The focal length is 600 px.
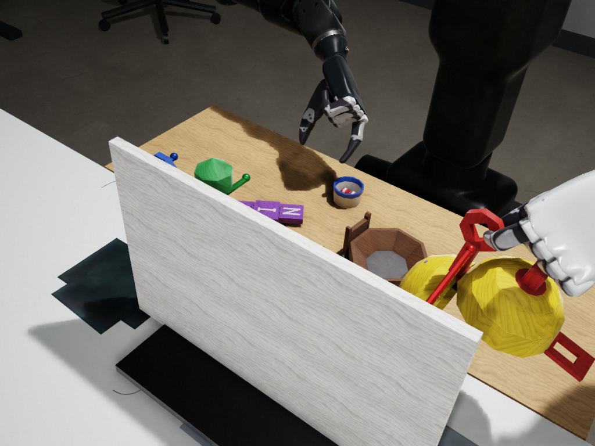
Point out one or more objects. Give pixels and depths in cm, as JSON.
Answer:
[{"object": "board", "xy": [293, 364], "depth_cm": 60.1}, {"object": "cup", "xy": [350, 201], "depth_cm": 93.6}]

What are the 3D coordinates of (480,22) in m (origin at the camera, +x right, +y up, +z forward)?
(0.282, 0.308, 0.919)

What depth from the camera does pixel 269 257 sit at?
530mm

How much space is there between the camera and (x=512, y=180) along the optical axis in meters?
1.21

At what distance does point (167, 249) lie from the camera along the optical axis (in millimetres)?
637

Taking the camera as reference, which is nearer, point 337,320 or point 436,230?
point 337,320

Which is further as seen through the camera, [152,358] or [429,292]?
[152,358]

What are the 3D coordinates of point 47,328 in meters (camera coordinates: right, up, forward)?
(-0.310, -0.132, 0.741)

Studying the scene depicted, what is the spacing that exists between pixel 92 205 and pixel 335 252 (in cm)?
38.3

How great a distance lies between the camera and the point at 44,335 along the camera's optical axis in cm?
73.3

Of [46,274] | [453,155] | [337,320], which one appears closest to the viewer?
[337,320]

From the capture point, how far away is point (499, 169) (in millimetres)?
2373

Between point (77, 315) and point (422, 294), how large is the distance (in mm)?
436

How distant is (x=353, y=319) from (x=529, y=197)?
193.8 cm

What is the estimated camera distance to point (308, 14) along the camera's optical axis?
3.032 ft

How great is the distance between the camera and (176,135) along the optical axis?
3.545ft

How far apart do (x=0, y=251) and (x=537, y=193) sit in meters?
1.96

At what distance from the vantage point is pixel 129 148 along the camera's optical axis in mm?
587
